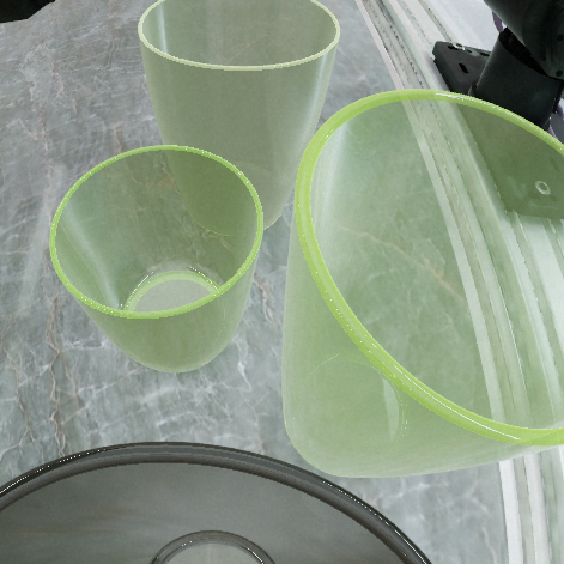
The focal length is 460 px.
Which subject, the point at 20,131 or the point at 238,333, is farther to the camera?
the point at 20,131

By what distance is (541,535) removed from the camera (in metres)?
0.193

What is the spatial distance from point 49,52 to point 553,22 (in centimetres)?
38.4

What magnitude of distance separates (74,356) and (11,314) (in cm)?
4.6

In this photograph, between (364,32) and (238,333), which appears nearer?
(238,333)

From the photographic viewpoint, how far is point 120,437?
184 mm

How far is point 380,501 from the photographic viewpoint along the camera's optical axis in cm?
18.2

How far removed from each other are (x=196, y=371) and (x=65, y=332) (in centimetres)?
7.0

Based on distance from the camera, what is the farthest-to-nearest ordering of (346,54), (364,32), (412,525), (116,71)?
1. (364,32)
2. (346,54)
3. (116,71)
4. (412,525)

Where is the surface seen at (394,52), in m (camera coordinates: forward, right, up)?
(0.402, 0.112, 0.225)

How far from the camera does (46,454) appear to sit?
0.575 feet

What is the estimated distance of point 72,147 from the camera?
0.889ft

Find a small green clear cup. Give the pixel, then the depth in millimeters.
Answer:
[187, 242], 212 millimeters

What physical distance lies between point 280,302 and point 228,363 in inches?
1.62

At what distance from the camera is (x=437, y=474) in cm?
19.0

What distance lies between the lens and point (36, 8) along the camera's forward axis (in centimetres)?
17.9

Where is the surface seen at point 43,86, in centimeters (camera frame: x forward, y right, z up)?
(30.6, -18.4, 15.9)

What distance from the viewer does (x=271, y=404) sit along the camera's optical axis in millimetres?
200
